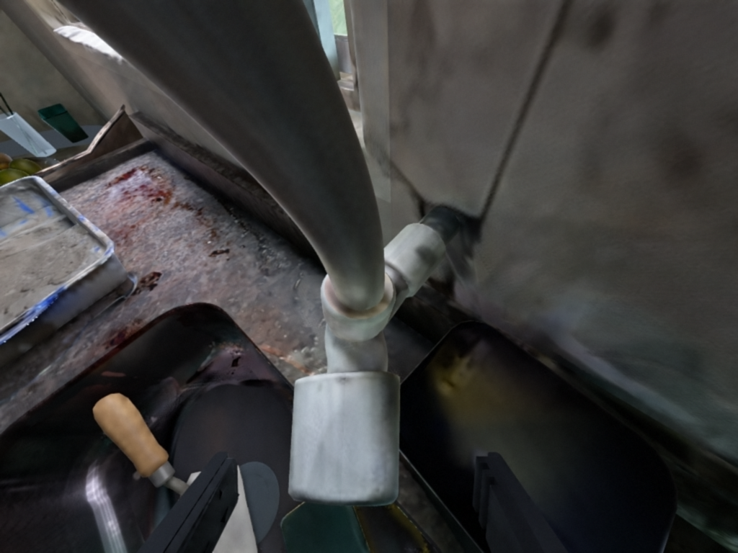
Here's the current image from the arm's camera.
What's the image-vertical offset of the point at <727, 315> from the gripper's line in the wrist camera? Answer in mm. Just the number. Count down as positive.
-38
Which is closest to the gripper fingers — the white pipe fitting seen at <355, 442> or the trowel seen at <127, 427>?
white pipe fitting
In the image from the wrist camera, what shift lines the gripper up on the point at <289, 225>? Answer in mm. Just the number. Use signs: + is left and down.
(+104, -90)
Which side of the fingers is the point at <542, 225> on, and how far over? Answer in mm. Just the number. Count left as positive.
-90
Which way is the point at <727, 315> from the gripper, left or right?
right
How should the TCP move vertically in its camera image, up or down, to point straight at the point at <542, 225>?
up
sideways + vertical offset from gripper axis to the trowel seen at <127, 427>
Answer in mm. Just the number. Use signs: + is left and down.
(+274, +143)
